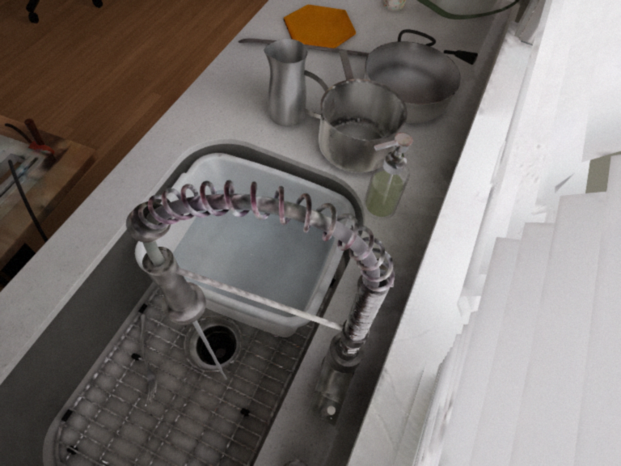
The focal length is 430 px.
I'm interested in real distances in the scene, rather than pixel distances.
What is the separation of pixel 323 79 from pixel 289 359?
25.88 inches

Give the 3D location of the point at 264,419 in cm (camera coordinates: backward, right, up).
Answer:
(-84.9, -9.2, -37.1)

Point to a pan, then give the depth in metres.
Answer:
(398,64), 1.069 metres

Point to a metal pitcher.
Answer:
(292,85)

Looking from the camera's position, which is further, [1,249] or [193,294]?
[1,249]

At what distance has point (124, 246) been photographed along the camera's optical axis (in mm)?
821

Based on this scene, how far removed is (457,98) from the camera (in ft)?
3.381

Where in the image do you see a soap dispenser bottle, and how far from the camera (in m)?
[384, 184], 0.737 m

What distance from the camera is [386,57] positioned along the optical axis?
41.01 inches

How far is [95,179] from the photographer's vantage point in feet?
6.381

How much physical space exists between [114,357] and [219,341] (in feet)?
0.737

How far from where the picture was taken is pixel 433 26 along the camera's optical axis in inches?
46.31

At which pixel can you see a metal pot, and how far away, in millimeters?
[384,113], 916 millimeters

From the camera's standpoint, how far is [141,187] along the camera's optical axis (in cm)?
83.7

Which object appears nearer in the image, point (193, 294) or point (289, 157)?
point (193, 294)

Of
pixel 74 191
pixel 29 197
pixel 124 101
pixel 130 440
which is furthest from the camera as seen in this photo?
pixel 124 101

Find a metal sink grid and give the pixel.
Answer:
[71, 448]

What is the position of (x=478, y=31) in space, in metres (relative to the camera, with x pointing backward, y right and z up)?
(-1.176, 0.462, 0.553)

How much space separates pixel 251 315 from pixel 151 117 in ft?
5.677

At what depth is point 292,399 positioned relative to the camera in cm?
65.3

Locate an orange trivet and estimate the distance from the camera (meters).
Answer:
(302, 20), 1.139 meters

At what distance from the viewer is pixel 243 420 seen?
0.851 metres

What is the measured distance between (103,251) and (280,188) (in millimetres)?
577
